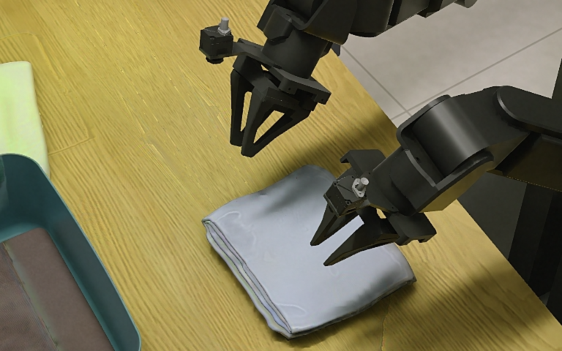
Operator: i need the depth for the surface at (x=177, y=249)
Robot: Its depth is about 1.45 m.
Operator: The surface at (x=105, y=168) is how far from the camera?
Robot: Depth: 1.52 m.
Operator: How far from the camera would you say the surface at (x=368, y=122) is?
Robot: Depth: 1.57 m.
Operator: Please report the distance between the lens and the surface at (x=157, y=242).
Robot: 1.46 m.
Operator: In three-dimensional space, how far apart are the surface at (x=368, y=122) and the surface at (x=177, y=249)?
Robot: Approximately 0.29 m.
Operator: What's the length of the vector from the surface at (x=414, y=3) to the surface at (x=157, y=242)?
Robot: It comes to 0.38 m.
Operator: Tell me the distance between the camera and the surface at (x=414, y=3).
Robot: It's roughly 1.42 m from the lens.
